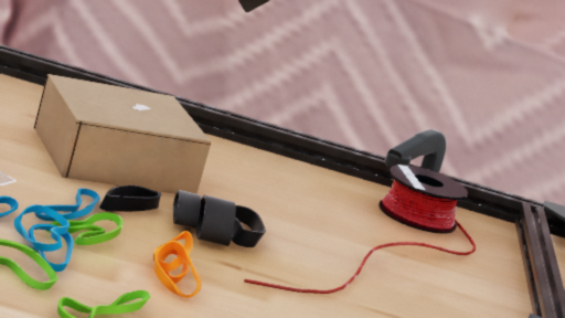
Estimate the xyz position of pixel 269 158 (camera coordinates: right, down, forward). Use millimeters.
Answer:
(-11, 0, 1490)

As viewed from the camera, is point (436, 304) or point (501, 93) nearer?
point (436, 304)

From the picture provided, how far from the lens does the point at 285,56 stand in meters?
2.193

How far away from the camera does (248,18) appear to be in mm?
2175

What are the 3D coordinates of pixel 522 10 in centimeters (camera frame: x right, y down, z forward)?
(29.9, -18.5, 220.6)

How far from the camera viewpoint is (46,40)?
2.166 m

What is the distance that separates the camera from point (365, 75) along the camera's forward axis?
7.249 ft

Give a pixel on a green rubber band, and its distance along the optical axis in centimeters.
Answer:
(82, 308), 106.7 centimeters

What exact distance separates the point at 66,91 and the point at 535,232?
1.295 ft

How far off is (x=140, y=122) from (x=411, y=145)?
279 mm

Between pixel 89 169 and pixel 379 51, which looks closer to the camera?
pixel 89 169

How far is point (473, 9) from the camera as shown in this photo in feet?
7.207

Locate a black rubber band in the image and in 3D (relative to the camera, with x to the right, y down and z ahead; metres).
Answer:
(221, 226), at (-0.043, 0.048, 1.243)

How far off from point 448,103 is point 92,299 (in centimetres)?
119.2

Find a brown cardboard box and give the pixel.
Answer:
(99, 119)

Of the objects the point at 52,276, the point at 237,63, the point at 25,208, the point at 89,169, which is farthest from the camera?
the point at 237,63

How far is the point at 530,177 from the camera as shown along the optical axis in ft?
7.476

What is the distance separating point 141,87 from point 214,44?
0.678 metres

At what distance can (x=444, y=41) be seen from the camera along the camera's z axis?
7.235ft

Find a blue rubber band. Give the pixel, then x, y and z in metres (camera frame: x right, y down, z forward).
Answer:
[60,207], at (-0.153, 0.033, 1.223)

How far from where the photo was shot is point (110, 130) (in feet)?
4.242
